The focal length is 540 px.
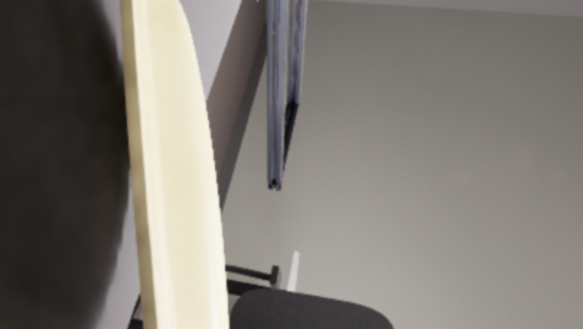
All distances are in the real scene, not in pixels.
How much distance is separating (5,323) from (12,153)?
0.052m

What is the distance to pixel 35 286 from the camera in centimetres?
16.2

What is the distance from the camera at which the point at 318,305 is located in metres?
1.830

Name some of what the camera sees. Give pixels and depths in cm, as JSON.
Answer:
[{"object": "oval plate", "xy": [198, 277], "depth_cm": 8.6}]

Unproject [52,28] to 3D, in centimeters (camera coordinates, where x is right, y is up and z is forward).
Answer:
(-7.2, 4.1, 15.6)

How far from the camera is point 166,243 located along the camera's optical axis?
82mm

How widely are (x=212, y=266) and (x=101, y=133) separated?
13.0cm

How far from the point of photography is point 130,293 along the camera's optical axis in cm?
25.7

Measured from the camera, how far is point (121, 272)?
0.791 ft

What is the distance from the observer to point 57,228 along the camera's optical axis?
0.173 m

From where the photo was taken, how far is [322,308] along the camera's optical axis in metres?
1.825

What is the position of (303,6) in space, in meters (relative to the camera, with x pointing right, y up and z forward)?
(0.012, 0.215, 0.780)

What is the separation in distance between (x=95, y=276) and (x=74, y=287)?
0.019 meters

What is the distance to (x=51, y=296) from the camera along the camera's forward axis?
174 millimetres
